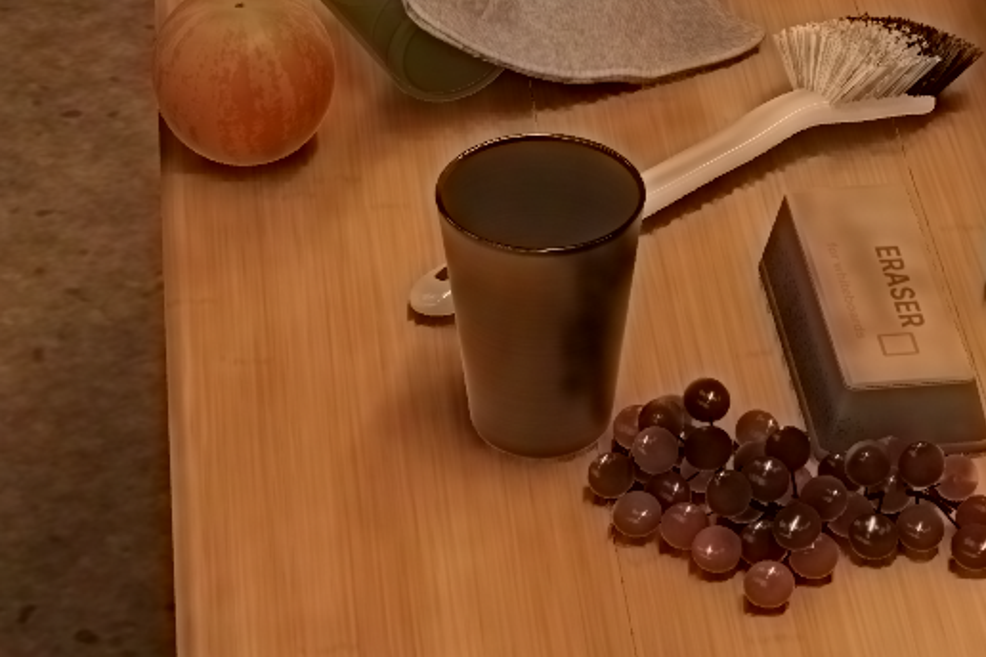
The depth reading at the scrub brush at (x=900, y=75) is 1.48 meters.
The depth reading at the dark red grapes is 1.29 meters.
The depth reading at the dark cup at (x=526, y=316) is 1.28 meters.
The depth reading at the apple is 1.43 meters.
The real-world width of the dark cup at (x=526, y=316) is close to 0.06 meters.
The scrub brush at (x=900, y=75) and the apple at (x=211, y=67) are 0.27 meters apart.
